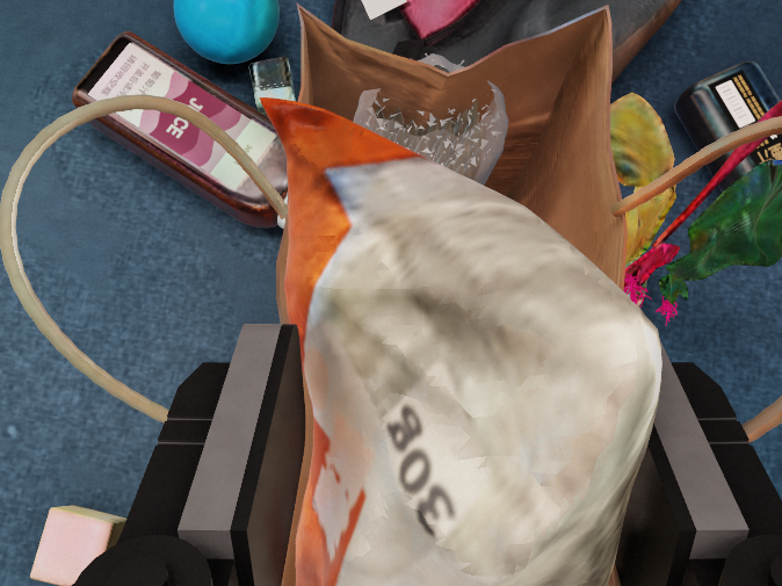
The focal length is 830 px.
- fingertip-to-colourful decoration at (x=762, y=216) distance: 27.5 cm
